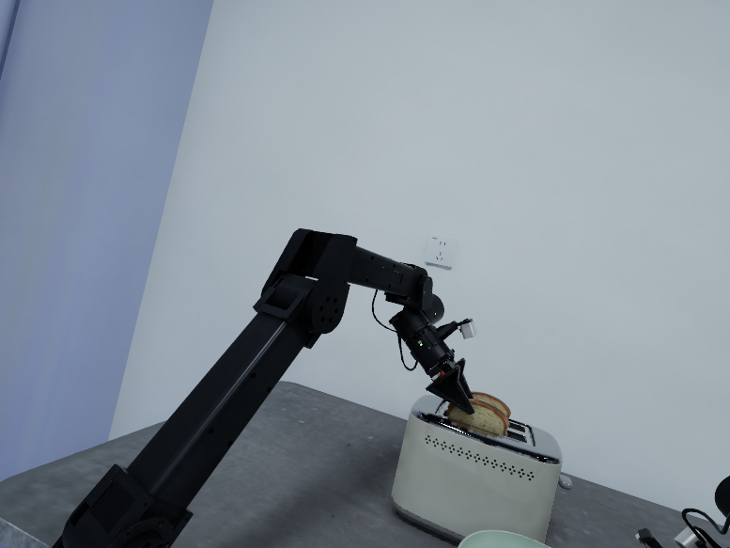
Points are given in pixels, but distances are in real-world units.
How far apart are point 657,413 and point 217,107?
5.358 ft

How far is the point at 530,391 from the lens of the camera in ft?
3.30

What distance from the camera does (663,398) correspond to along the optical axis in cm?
90.8

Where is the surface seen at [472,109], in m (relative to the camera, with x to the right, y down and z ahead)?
(0.316, -0.482, 1.111)

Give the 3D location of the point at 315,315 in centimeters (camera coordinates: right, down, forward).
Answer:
(-5.3, 4.5, 42.2)

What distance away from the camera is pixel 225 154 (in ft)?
4.50

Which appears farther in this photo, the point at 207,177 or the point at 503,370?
the point at 207,177

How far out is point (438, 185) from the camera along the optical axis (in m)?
1.13

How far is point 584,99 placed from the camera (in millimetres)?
1015

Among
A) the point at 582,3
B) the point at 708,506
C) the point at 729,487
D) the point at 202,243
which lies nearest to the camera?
the point at 729,487

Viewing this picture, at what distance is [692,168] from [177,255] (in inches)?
62.25

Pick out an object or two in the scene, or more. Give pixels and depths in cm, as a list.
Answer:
- bread slice (490, 420): 61.5 cm

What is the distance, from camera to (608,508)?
0.82 m

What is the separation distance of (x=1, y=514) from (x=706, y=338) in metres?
1.33

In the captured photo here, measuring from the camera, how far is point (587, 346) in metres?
0.97

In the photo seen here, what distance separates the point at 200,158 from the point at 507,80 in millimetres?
1058

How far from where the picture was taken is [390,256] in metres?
1.16

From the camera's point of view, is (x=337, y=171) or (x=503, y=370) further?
(x=337, y=171)
